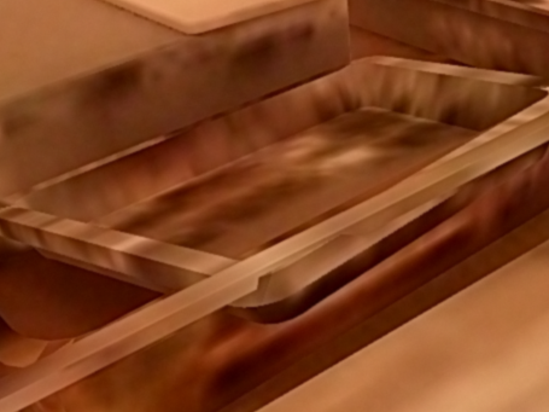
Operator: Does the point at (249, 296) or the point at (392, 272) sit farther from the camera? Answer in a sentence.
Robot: From the camera's viewpoint, the farther of the point at (249, 296) and the point at (392, 272) is the point at (392, 272).
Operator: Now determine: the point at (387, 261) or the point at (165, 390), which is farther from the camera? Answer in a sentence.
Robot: Of the point at (387, 261) and the point at (165, 390), the more distant from the viewpoint is the point at (387, 261).
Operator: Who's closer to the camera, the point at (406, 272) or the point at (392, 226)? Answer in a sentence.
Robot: Between the point at (406, 272) and the point at (392, 226), the one that comes first in depth is the point at (392, 226).
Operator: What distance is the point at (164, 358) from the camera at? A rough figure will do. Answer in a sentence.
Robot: The distance between the lens and the point at (164, 358) is 11 inches.
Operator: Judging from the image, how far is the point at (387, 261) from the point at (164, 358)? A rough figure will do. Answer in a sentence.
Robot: A straight line from the point at (387, 261) to the point at (164, 358) would be 4 inches long.
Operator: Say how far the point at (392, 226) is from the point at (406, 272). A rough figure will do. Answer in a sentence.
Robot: Measured in 3D, the distance from the point at (392, 226) to the point at (406, 272) is 3 inches.
